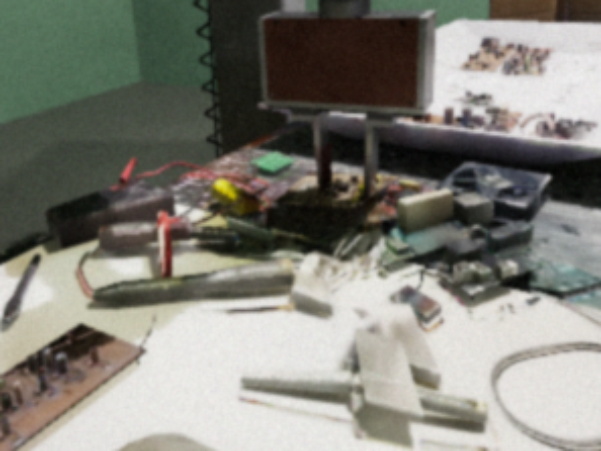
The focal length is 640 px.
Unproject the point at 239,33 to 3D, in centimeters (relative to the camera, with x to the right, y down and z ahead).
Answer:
(-10.7, -33.9, 109.3)

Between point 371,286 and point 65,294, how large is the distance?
23.7 cm

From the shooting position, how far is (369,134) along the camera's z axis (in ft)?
1.932

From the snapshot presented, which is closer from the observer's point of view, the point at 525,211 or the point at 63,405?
the point at 63,405

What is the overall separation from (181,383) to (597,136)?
53.0cm

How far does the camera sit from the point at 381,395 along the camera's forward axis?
36.4 centimetres

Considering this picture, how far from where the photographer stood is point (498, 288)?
0.491 m

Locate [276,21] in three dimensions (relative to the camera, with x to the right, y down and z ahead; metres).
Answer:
(-0.022, -0.185, 0.563)

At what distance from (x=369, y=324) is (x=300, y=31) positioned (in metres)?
0.267

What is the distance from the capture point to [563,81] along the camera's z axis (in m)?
1.018

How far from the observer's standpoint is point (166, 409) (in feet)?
1.243

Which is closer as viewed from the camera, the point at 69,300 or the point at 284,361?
the point at 284,361

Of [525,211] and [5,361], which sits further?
[525,211]

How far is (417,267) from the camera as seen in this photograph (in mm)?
519

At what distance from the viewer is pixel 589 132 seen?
738 mm

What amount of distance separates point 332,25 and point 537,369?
1.029ft

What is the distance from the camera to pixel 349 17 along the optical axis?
53.9cm
